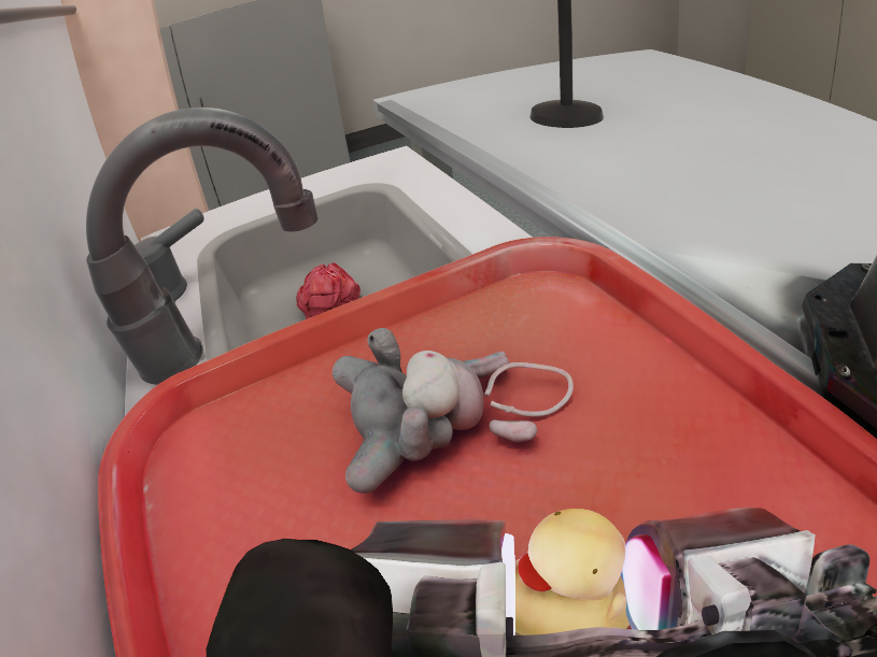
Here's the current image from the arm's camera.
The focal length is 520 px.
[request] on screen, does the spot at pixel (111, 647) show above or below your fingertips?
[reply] Below.
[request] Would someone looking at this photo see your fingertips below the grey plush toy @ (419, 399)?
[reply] Yes.
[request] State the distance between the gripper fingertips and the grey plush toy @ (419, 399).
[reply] 96 millimeters.
